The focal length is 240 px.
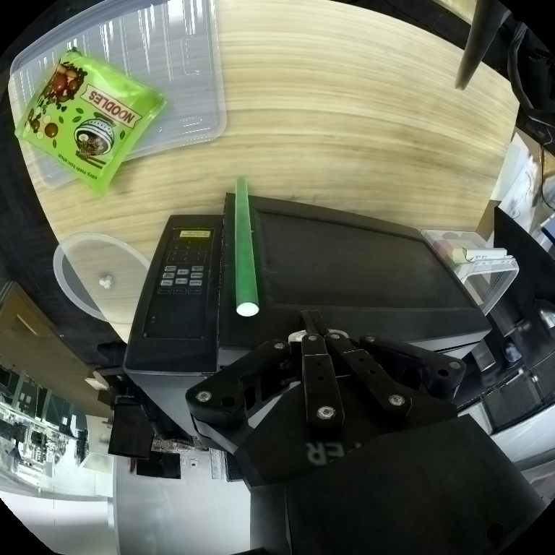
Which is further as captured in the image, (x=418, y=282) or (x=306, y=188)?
(x=306, y=188)

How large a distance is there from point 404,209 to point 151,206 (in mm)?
428

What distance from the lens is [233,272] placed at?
0.674ft

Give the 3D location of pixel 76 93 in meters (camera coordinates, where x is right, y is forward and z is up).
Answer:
(-0.220, 0.147, 0.202)

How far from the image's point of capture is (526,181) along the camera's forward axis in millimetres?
527

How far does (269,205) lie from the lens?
1.035ft

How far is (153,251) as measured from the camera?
1.258 ft

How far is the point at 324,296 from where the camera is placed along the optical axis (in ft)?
0.70

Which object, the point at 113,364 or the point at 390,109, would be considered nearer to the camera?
the point at 390,109

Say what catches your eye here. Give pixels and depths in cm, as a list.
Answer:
- glass turntable (85, 256): 34.6 cm

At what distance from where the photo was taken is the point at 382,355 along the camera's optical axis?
0.12m

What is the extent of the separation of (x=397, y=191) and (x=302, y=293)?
0.29 meters

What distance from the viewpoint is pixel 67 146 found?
183 millimetres

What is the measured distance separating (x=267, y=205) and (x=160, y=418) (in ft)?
4.39

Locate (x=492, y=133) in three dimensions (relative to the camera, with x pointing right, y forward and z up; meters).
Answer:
(0.413, 0.279, 0.277)

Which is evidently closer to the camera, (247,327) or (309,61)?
(247,327)

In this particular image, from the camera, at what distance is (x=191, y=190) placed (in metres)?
0.32

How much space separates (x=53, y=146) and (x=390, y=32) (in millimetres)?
452
